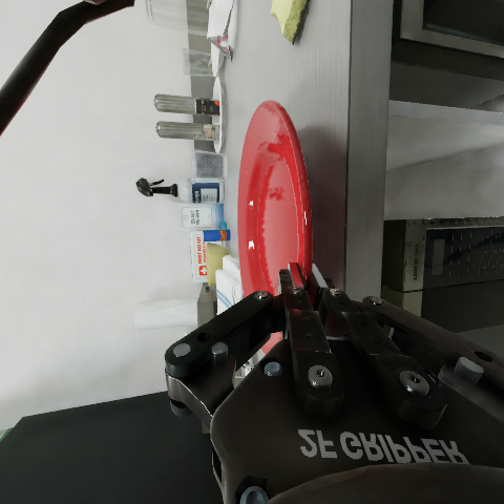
In the tool frame, what's the up-or-down component of the offset to the yellow sponge at pixel (288, 11) from the tool axis in millimetres?

up: 219

Tell me the along-axis distance from the gripper's tips to the yellow sponge at pixel (288, 11). Give it in millimetres.

157

To get my fingers lined up with the yellow sponge at pixel (288, 11), which way and how far do I move sideways in millimetres?

left: 4

